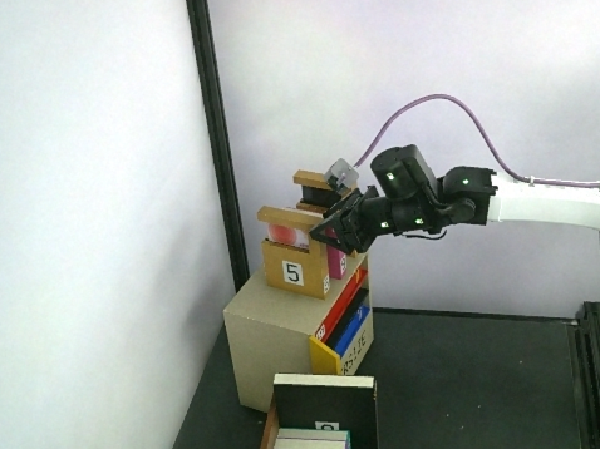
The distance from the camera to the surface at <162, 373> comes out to 4.4ft.
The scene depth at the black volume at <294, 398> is 3.9ft.
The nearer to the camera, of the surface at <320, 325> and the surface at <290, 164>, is the surface at <320, 325>.
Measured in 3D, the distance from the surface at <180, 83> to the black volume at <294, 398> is 1.9ft.
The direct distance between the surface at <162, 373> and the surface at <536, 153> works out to 2.6ft.
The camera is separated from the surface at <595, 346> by 4.9ft.
